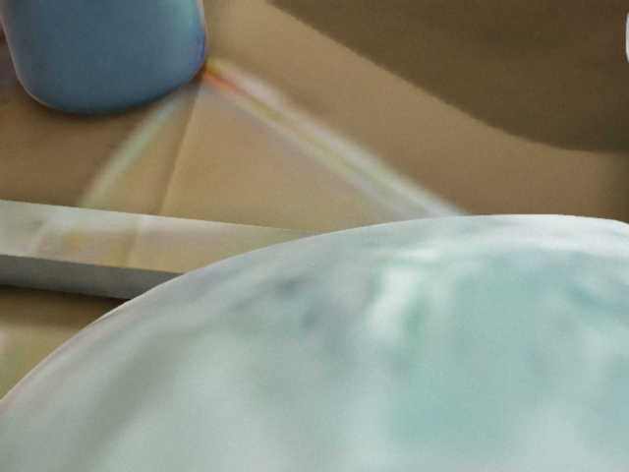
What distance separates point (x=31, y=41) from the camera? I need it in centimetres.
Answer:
37.5 centimetres
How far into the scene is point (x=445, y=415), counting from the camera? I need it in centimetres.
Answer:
18.4 centimetres
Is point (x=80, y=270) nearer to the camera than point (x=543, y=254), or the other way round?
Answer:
point (x=543, y=254)
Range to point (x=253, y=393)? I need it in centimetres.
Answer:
19.3 centimetres
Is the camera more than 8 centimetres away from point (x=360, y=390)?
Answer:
yes
